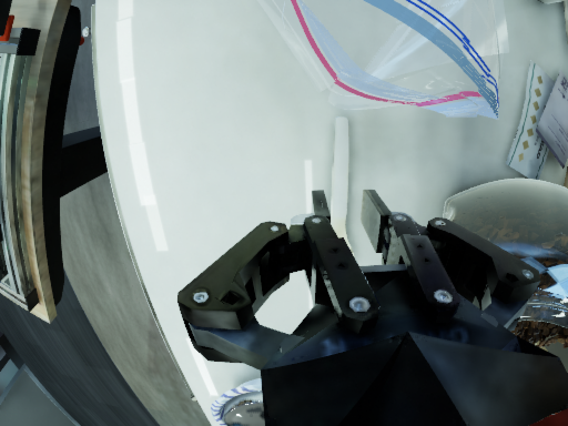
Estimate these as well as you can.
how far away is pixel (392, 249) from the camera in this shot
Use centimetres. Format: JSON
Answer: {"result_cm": 11.6}
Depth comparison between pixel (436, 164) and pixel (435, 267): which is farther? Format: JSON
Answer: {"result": "pixel (436, 164)"}
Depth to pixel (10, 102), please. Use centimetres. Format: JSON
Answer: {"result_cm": 23.9}
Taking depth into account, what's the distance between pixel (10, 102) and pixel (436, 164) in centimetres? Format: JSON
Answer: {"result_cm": 50.8}
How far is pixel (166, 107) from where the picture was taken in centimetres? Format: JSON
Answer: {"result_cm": 19.8}
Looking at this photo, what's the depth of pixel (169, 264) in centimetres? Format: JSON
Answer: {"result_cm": 25.3}
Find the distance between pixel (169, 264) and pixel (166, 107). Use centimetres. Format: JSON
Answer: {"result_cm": 14.2}
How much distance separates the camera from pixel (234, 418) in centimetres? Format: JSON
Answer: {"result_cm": 28.0}
